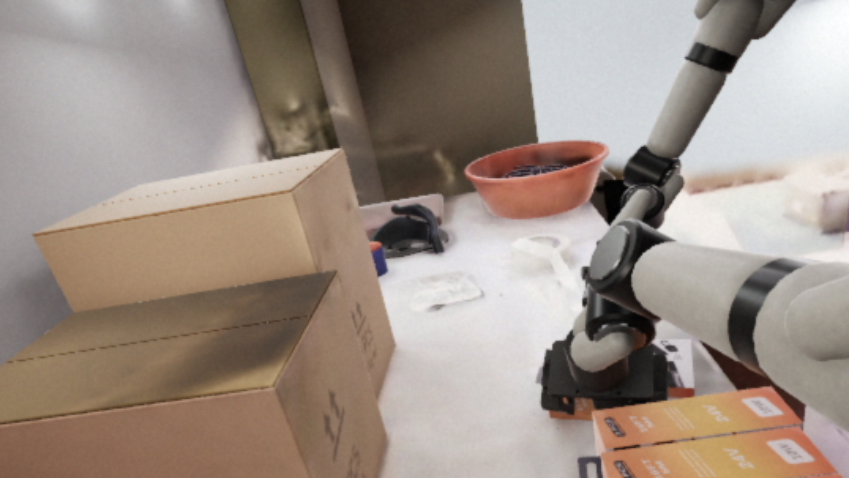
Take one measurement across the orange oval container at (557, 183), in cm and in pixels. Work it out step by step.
True size: about 29.9 cm
Opposite edges: (476, 190), (599, 170)
Size in the image = sqrt((599 - 476)^2 + (190 - 170)^2) = 125 px
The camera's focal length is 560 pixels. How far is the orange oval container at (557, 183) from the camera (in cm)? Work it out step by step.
Distance from the camera = focal length * true size / size in the image = 560 * 29.9 / 125 = 134.0 cm
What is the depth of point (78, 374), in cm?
50.7
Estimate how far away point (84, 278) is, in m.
0.68
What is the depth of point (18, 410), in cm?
46.6
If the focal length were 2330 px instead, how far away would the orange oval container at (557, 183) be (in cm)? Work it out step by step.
Distance from the camera = focal length * true size / size in the image = 2330 * 29.9 / 125 = 557.3 cm
